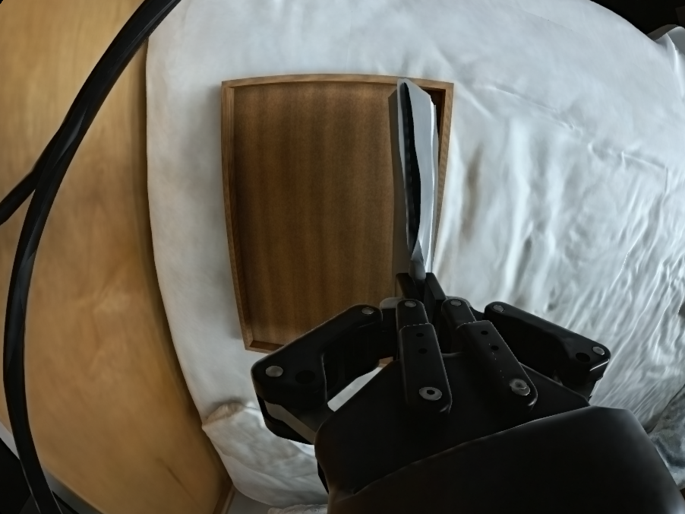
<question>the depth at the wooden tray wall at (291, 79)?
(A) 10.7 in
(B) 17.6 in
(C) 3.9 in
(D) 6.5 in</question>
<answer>A</answer>
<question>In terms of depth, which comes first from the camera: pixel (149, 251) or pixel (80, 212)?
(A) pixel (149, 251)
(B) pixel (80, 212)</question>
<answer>B</answer>
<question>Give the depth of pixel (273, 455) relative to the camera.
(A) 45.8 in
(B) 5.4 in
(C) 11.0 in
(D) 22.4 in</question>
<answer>D</answer>
